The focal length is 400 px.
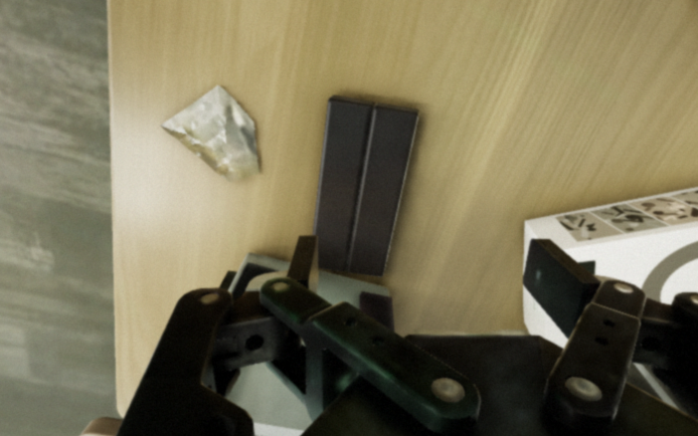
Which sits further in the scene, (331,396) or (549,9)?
(549,9)

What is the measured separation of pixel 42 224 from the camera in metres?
1.08

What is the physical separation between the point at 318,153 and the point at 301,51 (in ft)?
0.25

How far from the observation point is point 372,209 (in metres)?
0.32

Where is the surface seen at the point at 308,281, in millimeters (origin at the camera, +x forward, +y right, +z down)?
(121, -12, 19)

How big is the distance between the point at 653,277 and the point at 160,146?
390mm

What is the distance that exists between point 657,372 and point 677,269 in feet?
0.74

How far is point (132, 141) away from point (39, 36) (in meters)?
0.81

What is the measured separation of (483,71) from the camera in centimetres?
28.7

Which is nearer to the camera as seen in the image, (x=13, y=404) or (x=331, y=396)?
(x=331, y=396)

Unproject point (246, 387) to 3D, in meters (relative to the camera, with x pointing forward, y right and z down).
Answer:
(0.236, -0.060, 0.101)

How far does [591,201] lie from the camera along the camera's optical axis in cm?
32.8

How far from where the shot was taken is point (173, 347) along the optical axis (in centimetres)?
8.9

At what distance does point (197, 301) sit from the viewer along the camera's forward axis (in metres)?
0.10

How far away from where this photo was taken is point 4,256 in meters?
1.12

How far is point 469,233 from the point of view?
0.34 meters

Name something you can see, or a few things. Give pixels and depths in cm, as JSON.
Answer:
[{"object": "black block", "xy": [357, 209], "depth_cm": 32.2}]

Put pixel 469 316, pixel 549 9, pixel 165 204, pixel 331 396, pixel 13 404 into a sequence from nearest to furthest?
pixel 331 396 < pixel 549 9 < pixel 165 204 < pixel 469 316 < pixel 13 404
